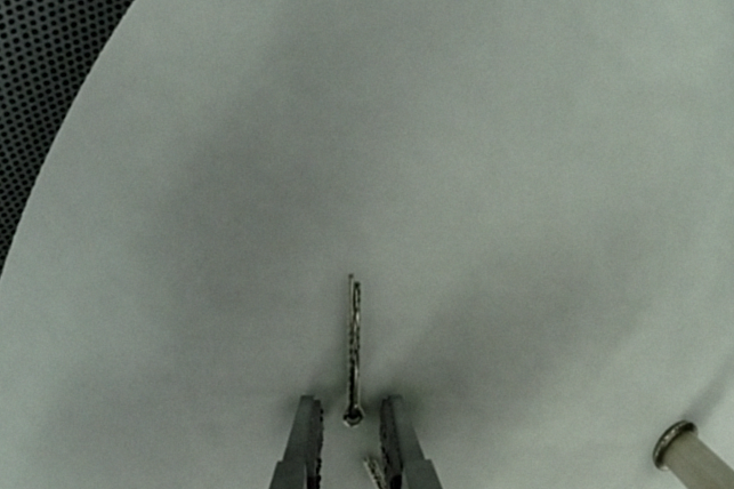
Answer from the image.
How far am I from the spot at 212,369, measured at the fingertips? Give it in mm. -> 50
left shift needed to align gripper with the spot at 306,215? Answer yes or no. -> yes
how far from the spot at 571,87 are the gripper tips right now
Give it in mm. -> 131
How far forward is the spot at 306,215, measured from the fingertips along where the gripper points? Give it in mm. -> 9
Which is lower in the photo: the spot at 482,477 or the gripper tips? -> the spot at 482,477
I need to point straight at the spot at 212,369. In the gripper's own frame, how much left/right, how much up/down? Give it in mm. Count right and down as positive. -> -47, -14
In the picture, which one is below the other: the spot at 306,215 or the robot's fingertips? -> the robot's fingertips
